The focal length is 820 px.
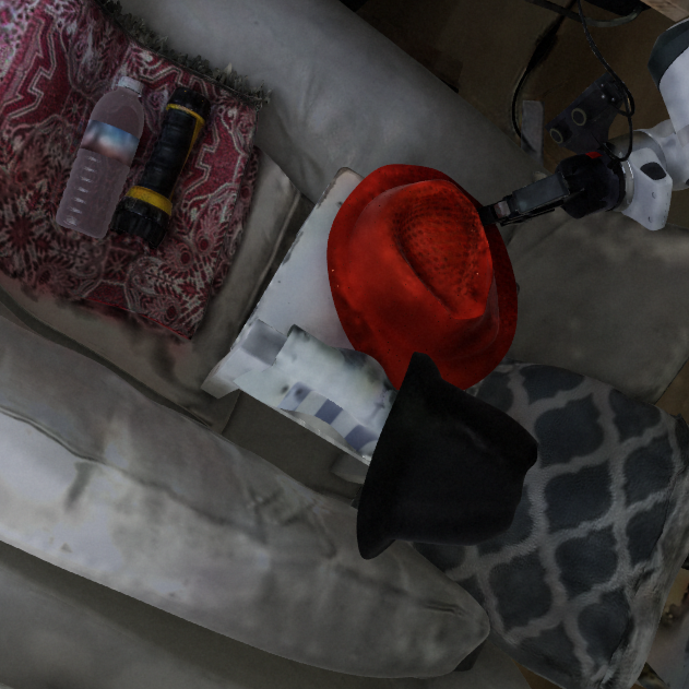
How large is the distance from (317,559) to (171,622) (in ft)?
0.65

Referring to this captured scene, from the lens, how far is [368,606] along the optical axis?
880 millimetres

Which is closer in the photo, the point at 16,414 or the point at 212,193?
the point at 16,414

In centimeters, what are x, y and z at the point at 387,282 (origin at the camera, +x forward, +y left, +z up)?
(86.4, -4.5, 6.5)

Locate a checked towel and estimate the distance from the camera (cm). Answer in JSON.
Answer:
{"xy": [310, 370], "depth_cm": 68.0}

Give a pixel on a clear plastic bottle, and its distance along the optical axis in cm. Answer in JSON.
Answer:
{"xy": [118, 129], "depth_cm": 98.6}

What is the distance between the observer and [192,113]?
1030mm

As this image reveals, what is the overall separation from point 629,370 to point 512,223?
0.967ft

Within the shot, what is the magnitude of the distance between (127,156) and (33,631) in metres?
0.55

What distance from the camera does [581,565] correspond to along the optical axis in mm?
1063

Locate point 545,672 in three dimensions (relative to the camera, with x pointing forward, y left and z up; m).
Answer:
(1.065, -0.260, -0.423)

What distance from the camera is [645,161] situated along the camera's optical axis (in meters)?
0.95

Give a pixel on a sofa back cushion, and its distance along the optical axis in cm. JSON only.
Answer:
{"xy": [78, 475], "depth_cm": 78.2}

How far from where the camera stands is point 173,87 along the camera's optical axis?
105.2 centimetres

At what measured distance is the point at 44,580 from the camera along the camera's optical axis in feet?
2.71

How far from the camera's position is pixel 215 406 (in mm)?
1158

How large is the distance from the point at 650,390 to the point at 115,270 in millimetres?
732

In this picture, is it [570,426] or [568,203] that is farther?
[570,426]

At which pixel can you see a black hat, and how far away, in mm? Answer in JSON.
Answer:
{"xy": [460, 459], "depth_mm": 696}

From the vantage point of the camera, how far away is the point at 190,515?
0.82 m
